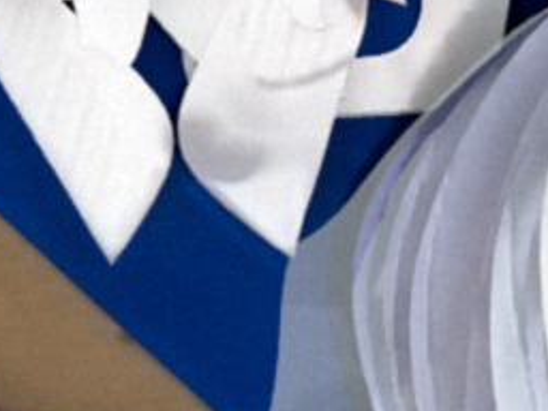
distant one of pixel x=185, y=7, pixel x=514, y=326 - Pixel x=185, y=7
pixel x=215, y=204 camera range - 23 in
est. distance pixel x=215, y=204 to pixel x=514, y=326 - 4 in
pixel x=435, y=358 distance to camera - 20 in
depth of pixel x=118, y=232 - 23 in
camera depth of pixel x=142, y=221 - 23 in
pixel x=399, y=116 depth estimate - 23 in
